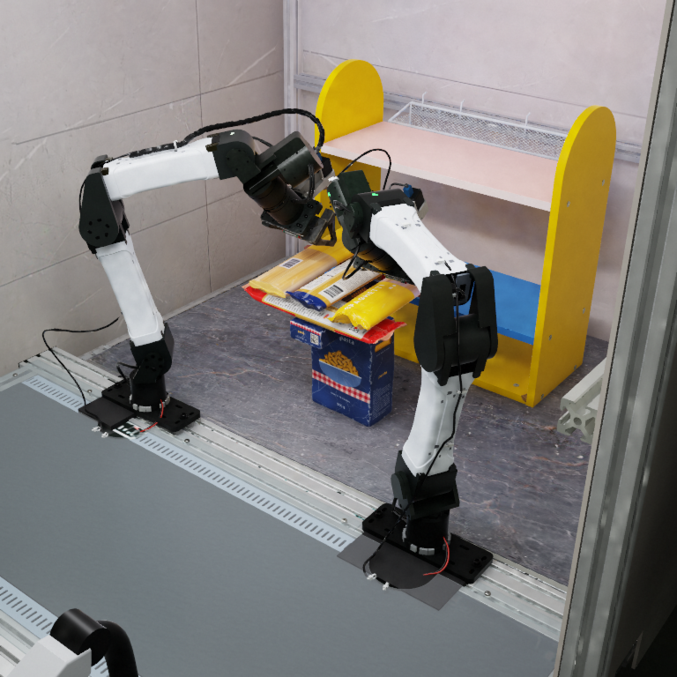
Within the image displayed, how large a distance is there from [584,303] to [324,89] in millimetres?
649

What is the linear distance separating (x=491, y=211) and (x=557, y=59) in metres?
0.359

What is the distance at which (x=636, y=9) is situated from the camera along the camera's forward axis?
178.4cm

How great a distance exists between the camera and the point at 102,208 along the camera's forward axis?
5.172 feet

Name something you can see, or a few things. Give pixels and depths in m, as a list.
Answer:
- yellow pasta bag [370, 301]: 1.603 m
- wire mesh basket [519, 125]: 1.977 m
- yellow shelf [572, 197]: 1.687 m

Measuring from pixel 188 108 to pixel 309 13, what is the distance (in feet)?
1.246

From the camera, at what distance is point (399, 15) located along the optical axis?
209.4cm

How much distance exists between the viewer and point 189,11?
2024mm

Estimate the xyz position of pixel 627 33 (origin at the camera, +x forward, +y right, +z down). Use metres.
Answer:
(1.811, 0.531, -0.562)

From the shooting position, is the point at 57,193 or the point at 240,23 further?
the point at 240,23

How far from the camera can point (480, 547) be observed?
4.840 feet

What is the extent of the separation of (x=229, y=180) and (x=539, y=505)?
1.099 meters

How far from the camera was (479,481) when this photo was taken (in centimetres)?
164.4

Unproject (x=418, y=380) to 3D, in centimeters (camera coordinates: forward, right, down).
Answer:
(192.9, 15.6, 8.2)

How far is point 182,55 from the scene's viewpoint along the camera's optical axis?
80.44 inches

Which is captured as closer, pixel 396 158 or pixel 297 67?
pixel 396 158

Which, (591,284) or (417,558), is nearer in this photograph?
(417,558)

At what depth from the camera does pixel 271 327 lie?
2.112 meters
